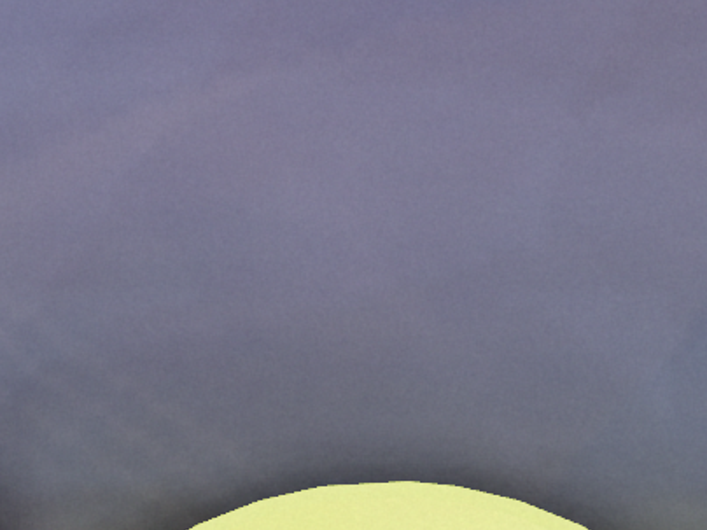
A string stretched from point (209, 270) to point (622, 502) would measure 37 millimeters.
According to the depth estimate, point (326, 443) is 188 millimeters from the camera.
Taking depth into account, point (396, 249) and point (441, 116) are 11 millimeters apart.
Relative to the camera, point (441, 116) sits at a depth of 179 millimeters.
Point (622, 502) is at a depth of 191 millimeters.
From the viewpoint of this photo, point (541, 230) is 182 millimeters away.
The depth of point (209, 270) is 183 millimeters.
